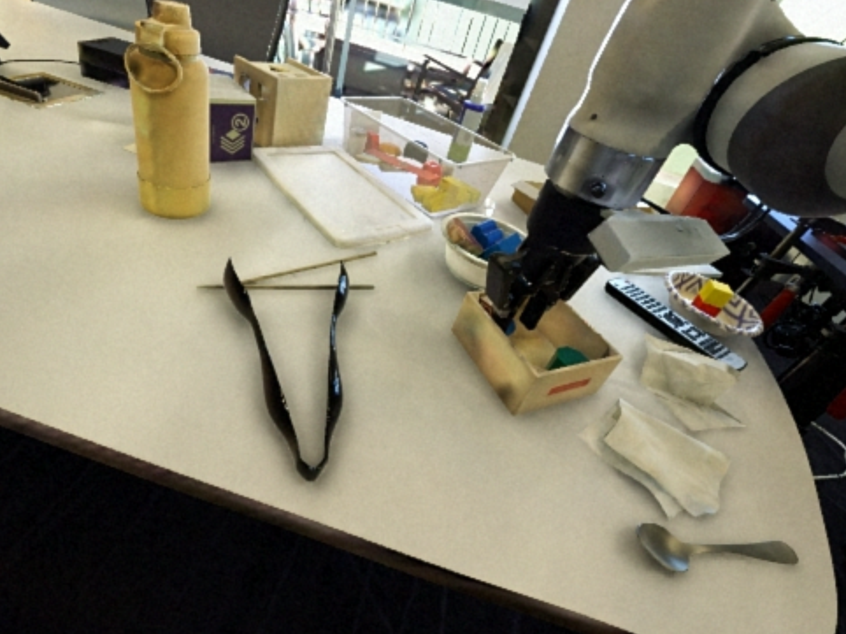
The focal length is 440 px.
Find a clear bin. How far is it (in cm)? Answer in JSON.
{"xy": [476, 158], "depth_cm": 89.0}
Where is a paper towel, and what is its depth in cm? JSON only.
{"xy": [701, 471], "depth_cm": 43.7}
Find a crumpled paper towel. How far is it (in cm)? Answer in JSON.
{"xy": [676, 378], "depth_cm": 53.5}
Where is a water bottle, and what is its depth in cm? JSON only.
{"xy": [169, 188], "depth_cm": 58.0}
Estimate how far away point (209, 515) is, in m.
1.00
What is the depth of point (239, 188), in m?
0.72
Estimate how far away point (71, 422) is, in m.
0.35
